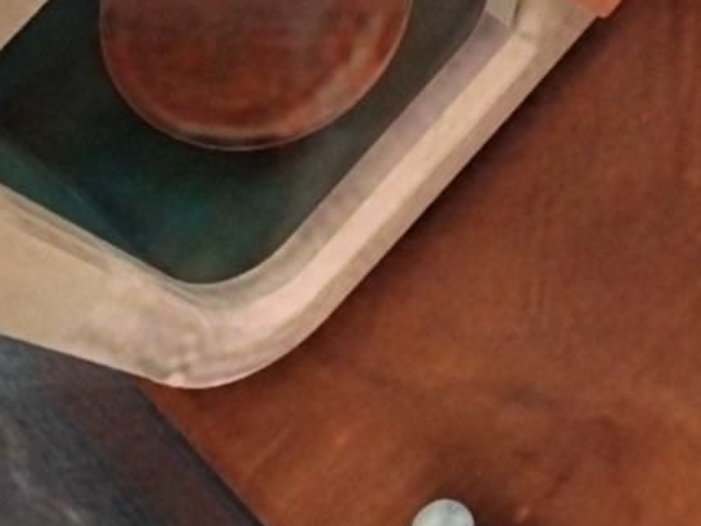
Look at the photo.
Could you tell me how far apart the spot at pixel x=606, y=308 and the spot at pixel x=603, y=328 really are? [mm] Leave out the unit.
5
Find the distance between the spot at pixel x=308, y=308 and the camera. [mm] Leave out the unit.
198
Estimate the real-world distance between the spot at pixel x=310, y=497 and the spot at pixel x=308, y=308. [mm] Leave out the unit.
52
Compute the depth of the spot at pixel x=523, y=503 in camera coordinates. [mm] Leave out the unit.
196
